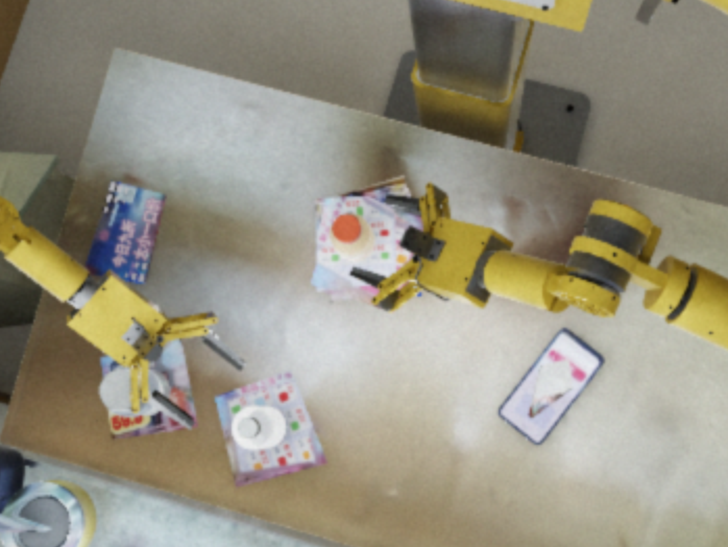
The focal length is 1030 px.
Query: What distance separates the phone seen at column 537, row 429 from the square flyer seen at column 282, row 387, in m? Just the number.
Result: 0.38
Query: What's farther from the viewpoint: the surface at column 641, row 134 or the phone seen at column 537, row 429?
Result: surface at column 641, row 134
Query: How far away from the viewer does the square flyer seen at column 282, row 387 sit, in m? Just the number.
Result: 1.53
